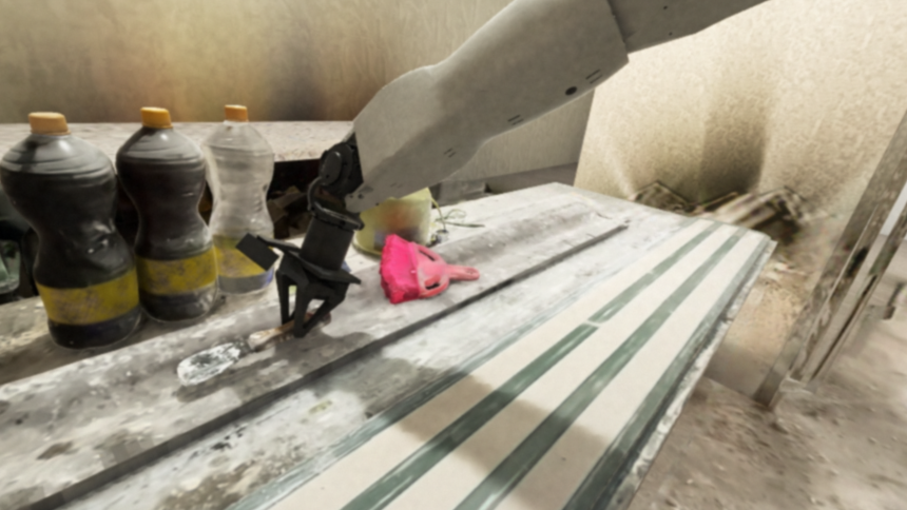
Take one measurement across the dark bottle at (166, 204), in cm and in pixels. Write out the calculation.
Actual size: about 26.4 cm
Edge pixels: (153, 127), (188, 320)
Size in pixels = sqrt((188 - 153)^2 + (320 - 127)^2) = 196 px
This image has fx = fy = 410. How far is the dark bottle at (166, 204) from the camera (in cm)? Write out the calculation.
Distance from the camera = focal length * actual size / size in pixels = 410 * 26.4 / 196 = 55.2 cm
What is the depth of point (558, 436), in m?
0.45
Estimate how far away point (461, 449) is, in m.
0.42
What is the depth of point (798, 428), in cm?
157.2
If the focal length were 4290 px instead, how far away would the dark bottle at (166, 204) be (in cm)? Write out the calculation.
Distance from the camera = focal length * actual size / size in pixels = 4290 * 26.4 / 196 = 577.8 cm
